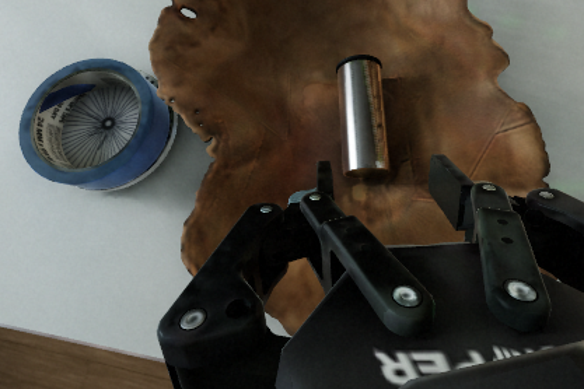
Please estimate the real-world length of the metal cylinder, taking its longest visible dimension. 85 mm
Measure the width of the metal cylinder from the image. 30 mm
